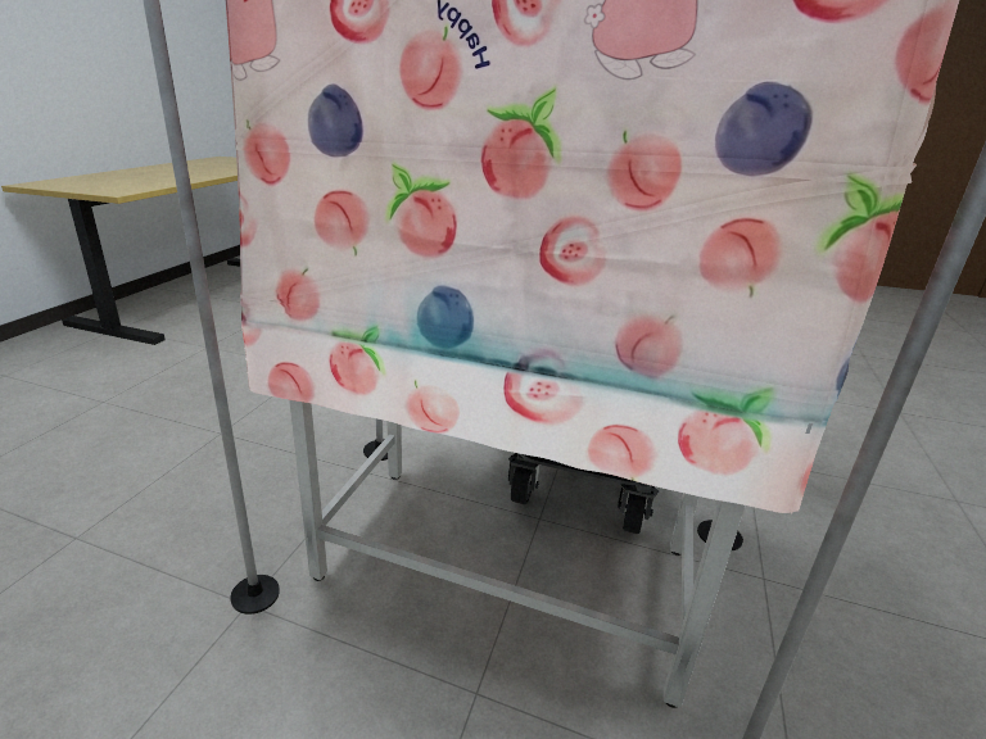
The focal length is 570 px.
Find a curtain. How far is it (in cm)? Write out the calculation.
Location: (462, 270)
Endpoints: (242, 256), (878, 256)
Apparent span = 878 - 242 = 636 px
True span ≈ 98.2 cm
Distance from the camera = focal length · true span / apparent span = 570 · 98.2 / 636 = 88.0 cm
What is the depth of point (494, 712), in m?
1.182
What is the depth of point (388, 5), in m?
0.835
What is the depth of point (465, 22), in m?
0.802
